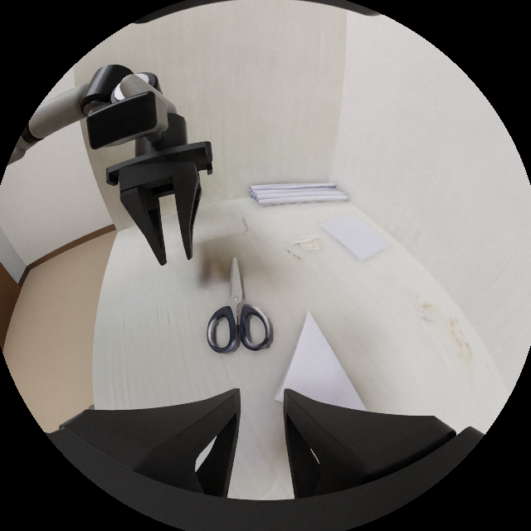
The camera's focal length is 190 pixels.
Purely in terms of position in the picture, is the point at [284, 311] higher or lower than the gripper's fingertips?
higher
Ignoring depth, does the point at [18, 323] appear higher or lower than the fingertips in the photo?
higher
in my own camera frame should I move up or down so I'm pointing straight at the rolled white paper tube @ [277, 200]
up
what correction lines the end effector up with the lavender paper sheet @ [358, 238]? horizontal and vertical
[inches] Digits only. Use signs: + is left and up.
[-6.3, +5.3]
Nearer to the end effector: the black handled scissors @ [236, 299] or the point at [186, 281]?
black handled scissors
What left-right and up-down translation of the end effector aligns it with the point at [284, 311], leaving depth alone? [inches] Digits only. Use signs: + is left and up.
[-0.9, +1.2]
